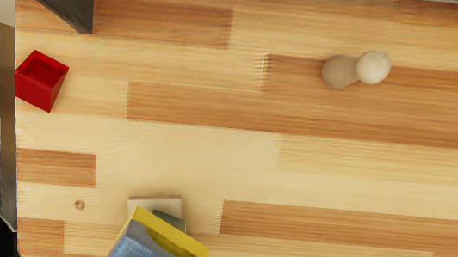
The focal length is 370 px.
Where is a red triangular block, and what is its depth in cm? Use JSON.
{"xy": [39, 77], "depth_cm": 27.0}
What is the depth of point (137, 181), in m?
0.304
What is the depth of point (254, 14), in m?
0.276
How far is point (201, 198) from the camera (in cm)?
30.7
